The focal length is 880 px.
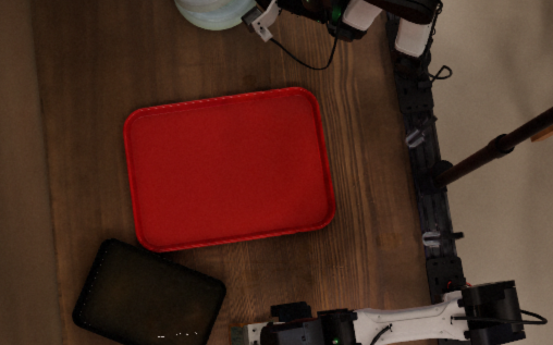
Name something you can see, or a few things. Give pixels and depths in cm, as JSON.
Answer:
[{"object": "red tray", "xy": [172, 160], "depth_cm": 180.4}, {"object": "black tray", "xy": [119, 311], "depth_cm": 174.7}]

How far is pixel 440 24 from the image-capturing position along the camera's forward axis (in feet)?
8.72

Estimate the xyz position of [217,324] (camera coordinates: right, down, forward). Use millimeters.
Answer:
(-119, 304, 1762)

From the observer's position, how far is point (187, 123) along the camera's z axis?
1.82m

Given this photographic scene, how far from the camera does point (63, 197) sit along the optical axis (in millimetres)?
1783

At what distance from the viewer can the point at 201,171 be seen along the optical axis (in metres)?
1.80

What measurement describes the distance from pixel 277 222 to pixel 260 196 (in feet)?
0.21

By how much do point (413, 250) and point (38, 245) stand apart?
0.74 m

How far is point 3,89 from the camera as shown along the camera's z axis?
1.51 meters

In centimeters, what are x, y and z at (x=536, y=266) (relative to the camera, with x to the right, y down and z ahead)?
(74.0, 26.7, 256.3)

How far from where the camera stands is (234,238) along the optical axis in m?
1.77

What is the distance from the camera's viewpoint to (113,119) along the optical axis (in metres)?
1.81

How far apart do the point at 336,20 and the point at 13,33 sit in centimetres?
62.0

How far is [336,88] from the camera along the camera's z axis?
1848 mm

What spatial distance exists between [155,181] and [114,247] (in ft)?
0.52
